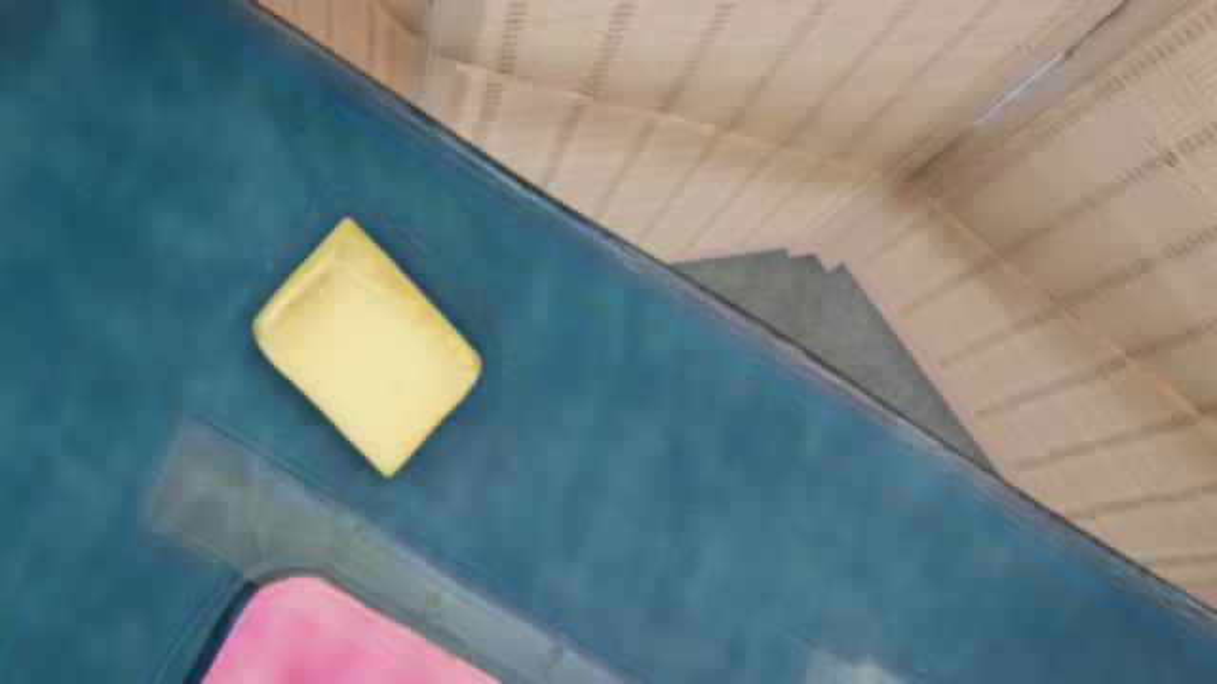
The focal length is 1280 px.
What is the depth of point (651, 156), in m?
1.068
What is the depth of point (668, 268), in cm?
71.5
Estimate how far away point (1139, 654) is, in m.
0.713
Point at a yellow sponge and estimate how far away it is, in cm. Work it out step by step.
Pixel: (341, 318)
Endpoints: (294, 273), (440, 421)
Size in the image = √((440 - 294)² + (421 - 273)²) = 208 px
True size ≈ 10.8 cm
Distance from the camera = focal length × true size / size in the image = 1280 × 10.8 / 208 = 66.5 cm
